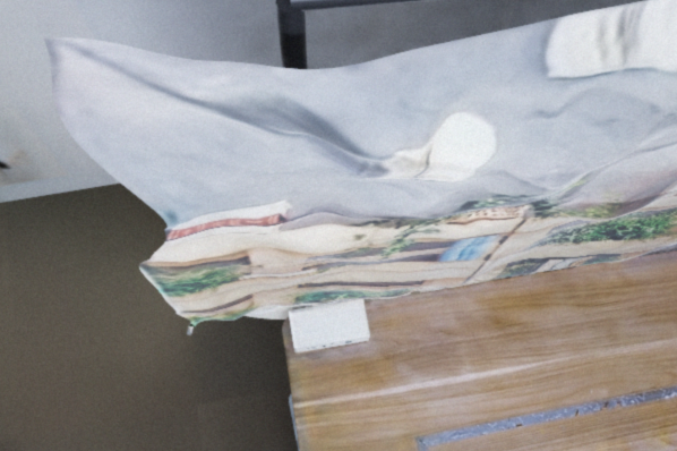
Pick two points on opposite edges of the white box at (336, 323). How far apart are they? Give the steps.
Actual size ≈ 14.0 cm
Edges: (291, 331), (367, 319)
Size in the image = sqrt((367 - 291)^2 + (331 - 319)^2) = 77 px
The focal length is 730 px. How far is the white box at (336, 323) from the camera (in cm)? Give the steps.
Distance = focal length * actual size / size in the image = 730 * 14.0 / 77 = 132.7 cm
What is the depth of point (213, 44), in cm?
174.9
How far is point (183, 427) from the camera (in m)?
2.145
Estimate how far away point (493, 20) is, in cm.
189.7
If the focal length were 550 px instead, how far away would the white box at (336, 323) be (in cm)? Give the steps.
Distance = focal length * actual size / size in the image = 550 * 14.0 / 77 = 100.0 cm
